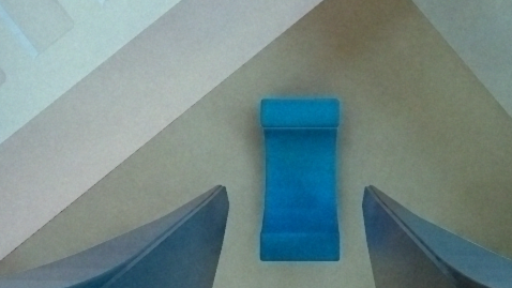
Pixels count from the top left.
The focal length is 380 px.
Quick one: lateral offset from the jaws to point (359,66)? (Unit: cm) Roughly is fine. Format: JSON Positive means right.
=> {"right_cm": 3}
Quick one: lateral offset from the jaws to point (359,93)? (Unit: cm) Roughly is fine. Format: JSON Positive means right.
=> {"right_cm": 3}
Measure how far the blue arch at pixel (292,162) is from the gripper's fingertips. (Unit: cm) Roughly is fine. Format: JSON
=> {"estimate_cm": 3}
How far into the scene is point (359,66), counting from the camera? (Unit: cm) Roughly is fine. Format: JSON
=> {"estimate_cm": 17}
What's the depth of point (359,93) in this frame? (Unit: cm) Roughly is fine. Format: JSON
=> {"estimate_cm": 17}
